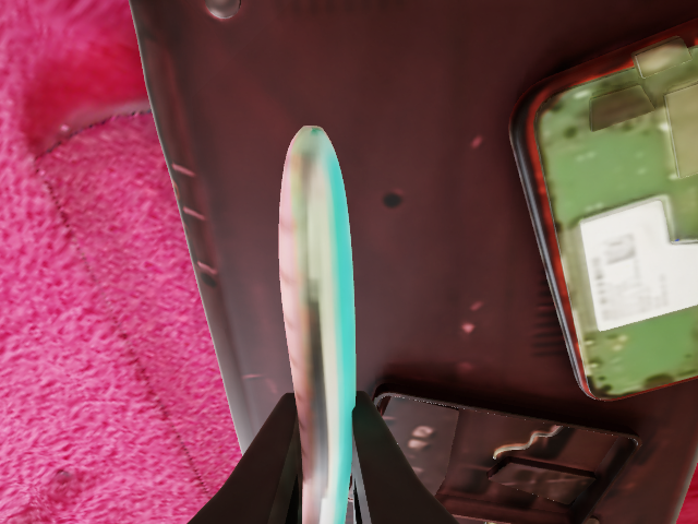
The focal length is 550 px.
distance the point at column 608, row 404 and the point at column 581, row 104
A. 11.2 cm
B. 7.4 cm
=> A
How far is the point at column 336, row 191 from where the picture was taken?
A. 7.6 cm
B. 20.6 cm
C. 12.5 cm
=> A
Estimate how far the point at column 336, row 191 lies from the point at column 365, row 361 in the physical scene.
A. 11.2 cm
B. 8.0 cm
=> A
